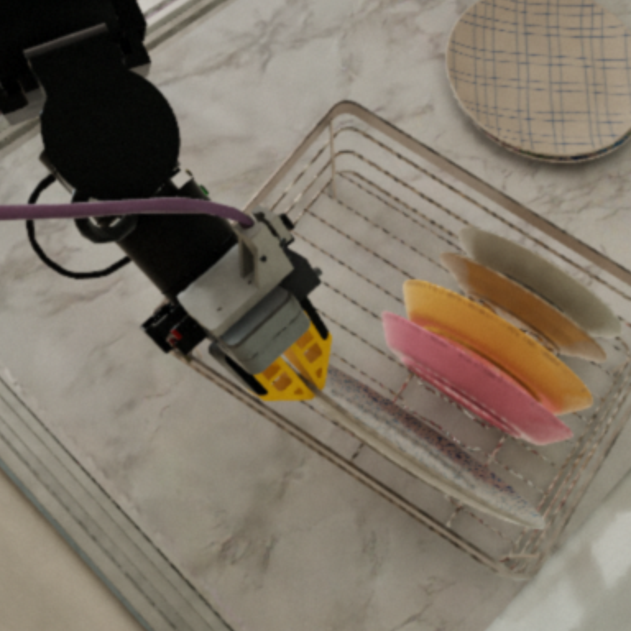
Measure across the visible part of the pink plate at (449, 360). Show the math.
Actual span ≈ 17.6 cm
Opposite edges: (383, 324), (558, 441)
Span in pixels = √((558 − 383)² + (441 − 324)²) = 211 px
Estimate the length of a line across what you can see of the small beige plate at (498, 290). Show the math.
Actual span ≈ 17.7 cm
Opposite edges: (439, 255), (602, 361)
Span in pixels = √((602 − 439)² + (361 − 255)²) = 194 px
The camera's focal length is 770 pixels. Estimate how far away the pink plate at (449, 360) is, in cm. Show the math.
Depth = focal length × actual span ÷ span in pixels = 770 × 17.6 ÷ 211 = 64.2 cm
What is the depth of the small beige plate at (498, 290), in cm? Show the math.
Depth = focal length × actual span ÷ span in pixels = 770 × 17.7 ÷ 194 = 70.3 cm
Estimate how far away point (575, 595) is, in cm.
52.2
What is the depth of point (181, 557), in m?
0.713
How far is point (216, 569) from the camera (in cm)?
71.3
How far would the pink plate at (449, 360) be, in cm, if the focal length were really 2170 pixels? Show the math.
Depth = focal length × actual span ÷ span in pixels = 2170 × 17.6 ÷ 211 = 181.0 cm
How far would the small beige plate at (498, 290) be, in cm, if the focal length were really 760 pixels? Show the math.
Depth = focal length × actual span ÷ span in pixels = 760 × 17.7 ÷ 194 = 69.3 cm
